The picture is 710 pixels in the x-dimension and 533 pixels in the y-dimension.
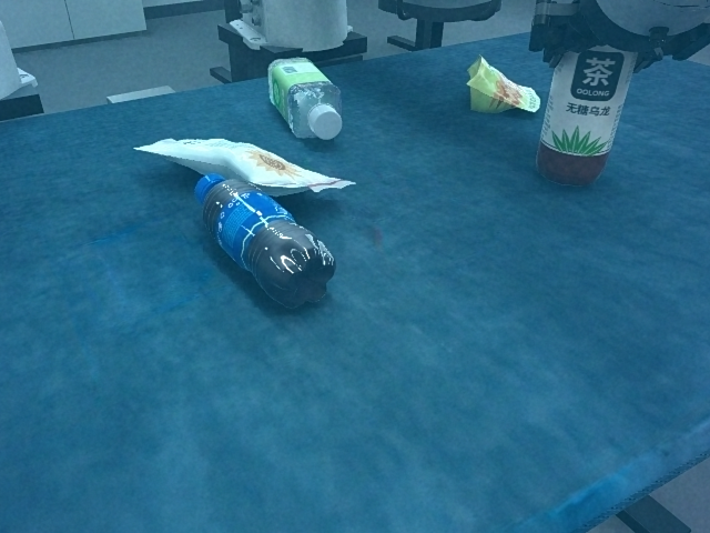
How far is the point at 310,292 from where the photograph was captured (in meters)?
0.424

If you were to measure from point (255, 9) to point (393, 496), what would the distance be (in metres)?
0.840

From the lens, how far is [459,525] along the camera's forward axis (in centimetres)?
29.9

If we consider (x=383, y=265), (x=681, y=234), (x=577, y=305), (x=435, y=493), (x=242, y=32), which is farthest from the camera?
(x=242, y=32)

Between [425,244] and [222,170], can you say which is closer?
[425,244]

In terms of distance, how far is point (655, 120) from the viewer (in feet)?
2.461

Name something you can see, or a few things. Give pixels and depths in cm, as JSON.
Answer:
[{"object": "clear drink bottle", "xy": [305, 86], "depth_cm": 66.0}, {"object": "brown tea drink bottle", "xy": [585, 83], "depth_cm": 53.6}, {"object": "dark cola drink bottle", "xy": [274, 259], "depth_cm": 40.6}, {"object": "yellow green snack packet", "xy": [485, 78], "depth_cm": 74.2}, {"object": "white snack packet", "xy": [190, 151], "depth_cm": 54.2}]

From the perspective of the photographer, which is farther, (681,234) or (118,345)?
(681,234)

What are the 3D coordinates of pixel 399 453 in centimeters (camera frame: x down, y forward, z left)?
(10.4, 33.3, -2.5)

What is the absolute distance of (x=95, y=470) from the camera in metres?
0.319

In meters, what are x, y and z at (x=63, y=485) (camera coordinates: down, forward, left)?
(0.115, 0.310, 0.153)

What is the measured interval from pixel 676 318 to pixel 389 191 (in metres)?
0.270

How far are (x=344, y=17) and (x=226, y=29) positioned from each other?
0.201 metres

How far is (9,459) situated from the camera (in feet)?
1.059

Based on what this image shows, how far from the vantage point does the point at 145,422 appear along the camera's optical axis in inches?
13.62

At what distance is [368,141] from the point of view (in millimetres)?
682

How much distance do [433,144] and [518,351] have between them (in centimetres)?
33.7

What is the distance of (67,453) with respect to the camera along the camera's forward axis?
327 mm
